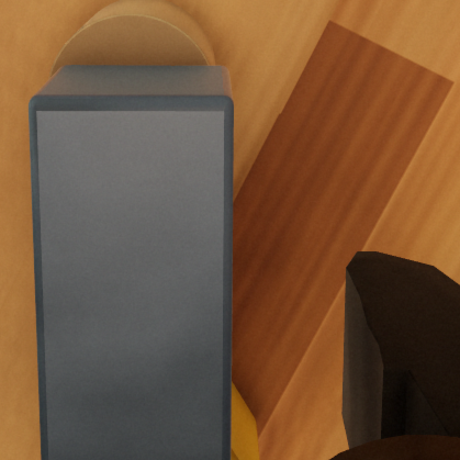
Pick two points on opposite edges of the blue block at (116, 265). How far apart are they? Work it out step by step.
True span ≈ 2.7 cm
Endpoints: (34, 265), (232, 265)
Apparent span = 232 − 34 = 198 px
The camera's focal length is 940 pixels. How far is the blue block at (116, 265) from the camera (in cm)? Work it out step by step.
Distance = focal length × true span / apparent span = 940 × 2.7 / 198 = 12.8 cm
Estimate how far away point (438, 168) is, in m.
0.186
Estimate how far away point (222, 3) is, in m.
0.179
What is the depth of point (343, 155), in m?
0.185
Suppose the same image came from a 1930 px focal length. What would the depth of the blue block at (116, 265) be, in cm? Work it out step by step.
Distance = focal length × true span / apparent span = 1930 × 2.7 / 198 = 26.3 cm
